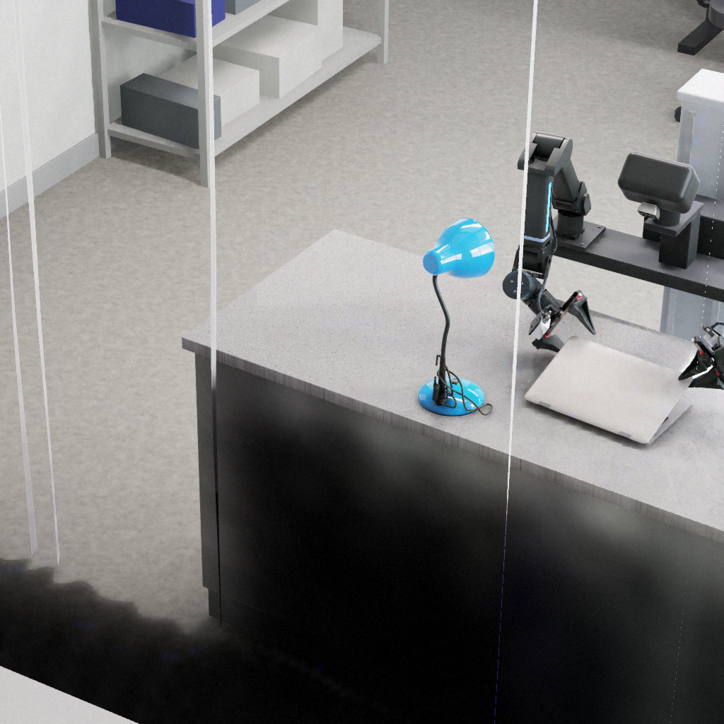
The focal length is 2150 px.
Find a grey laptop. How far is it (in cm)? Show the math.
Pixel: (634, 394)
Edge pixels: (545, 368), (681, 415)
Span in pixels = √((681 - 545)² + (415 - 368)²) = 144 px
Physical span ≈ 31.2 cm
Depth = focal length · physical span / span in pixels = 2150 · 31.2 / 144 = 465.8 cm
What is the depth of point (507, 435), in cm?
452.6
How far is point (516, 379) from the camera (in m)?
4.72
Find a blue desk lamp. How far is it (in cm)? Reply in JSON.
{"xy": [466, 242], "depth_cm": 445.1}
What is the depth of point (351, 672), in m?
5.08
